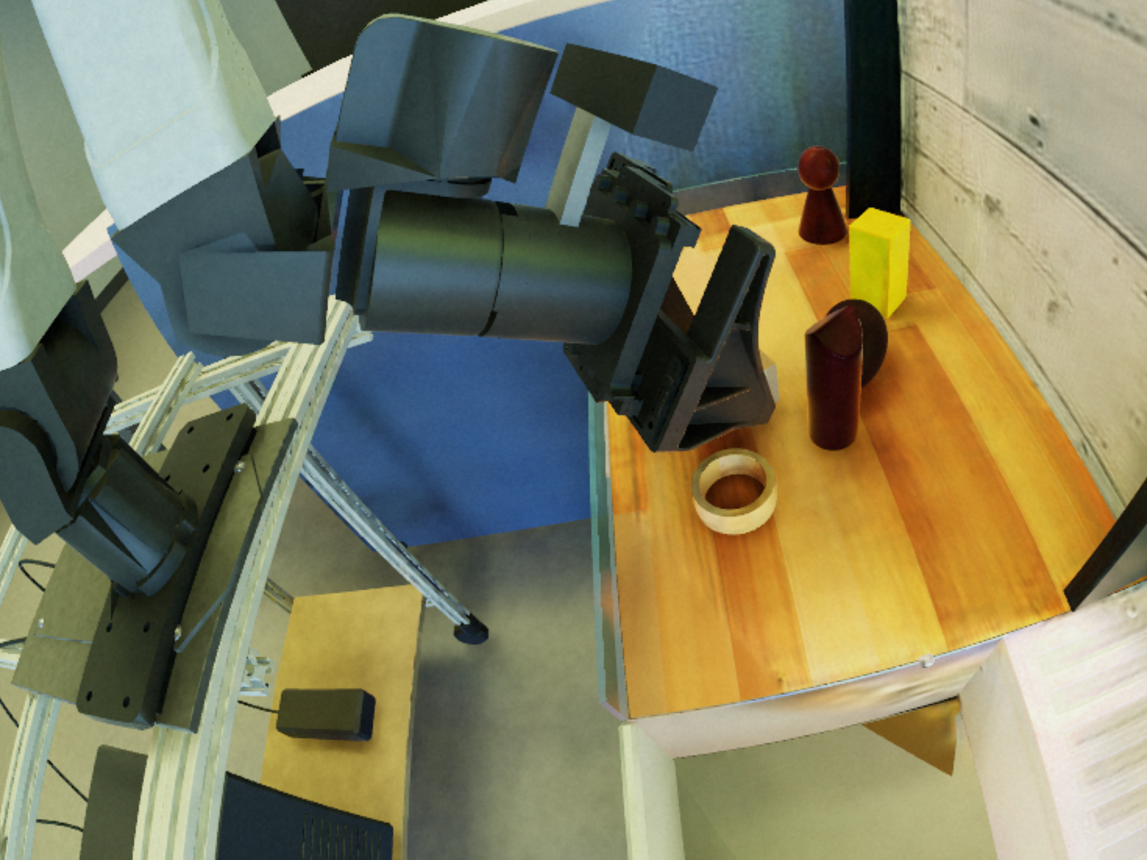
Out of the pale ring and the dark red pointed cylinder, which is closer in?
Answer: The dark red pointed cylinder.
Would you say the pale ring is wider than 0.02 meters? Answer yes or no.
Answer: Yes.
Tell me the distance from the camera to the yellow block at (890,234).
Answer: 0.318 meters.
Give me the direct distance from the pale ring at (751,465) to the dark red pointed cylinder at (838,356).
Answer: 0.073 meters.
